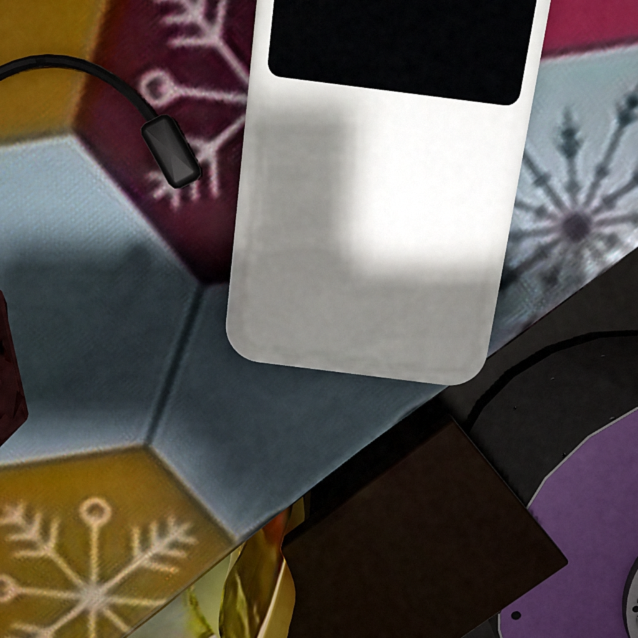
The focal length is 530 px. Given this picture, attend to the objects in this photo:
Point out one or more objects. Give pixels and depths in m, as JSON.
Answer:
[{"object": "black cable plug", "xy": [178, 177], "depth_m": 0.151}, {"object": "white power bank", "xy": [335, 286], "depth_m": 0.131}]

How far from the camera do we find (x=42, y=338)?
0.166 metres

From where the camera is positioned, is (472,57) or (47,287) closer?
(472,57)

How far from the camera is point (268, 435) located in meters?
0.170

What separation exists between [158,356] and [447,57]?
11.6 centimetres

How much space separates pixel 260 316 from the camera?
0.132 m

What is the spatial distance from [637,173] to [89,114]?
160mm

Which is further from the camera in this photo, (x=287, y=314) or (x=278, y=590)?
(x=278, y=590)

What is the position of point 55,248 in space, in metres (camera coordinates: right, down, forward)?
(-0.080, -0.021, 0.161)

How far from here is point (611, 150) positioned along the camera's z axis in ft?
0.507

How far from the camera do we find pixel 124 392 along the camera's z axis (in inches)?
6.63

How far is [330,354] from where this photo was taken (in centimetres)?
13.4

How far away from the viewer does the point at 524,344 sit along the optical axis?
0.916m

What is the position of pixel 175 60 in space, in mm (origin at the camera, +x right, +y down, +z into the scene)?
(-41, -74, 152)

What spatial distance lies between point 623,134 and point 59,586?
227 millimetres

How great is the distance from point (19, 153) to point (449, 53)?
123mm

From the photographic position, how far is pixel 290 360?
13.5cm

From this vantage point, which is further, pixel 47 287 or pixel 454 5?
pixel 47 287
